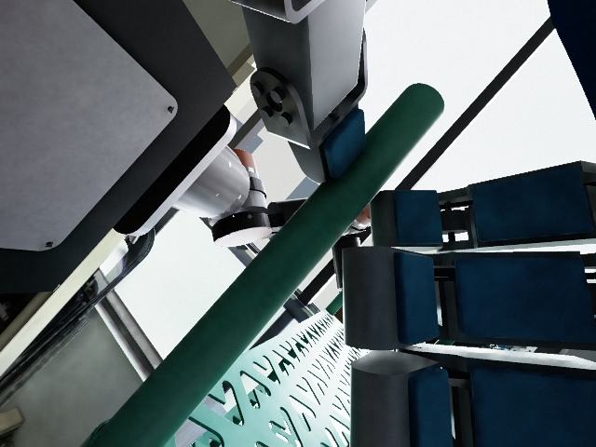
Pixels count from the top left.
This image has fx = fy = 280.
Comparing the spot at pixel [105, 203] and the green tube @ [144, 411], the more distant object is the spot at pixel [105, 203].
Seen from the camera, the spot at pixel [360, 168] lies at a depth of 11.0 cm.
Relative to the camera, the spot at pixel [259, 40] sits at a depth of 7.3 cm.
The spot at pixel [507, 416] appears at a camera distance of 7.4 cm.
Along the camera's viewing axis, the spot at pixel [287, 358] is 24.9 cm out.
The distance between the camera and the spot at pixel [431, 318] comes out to 7.6 cm.
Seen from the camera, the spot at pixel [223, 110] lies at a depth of 31.6 cm.
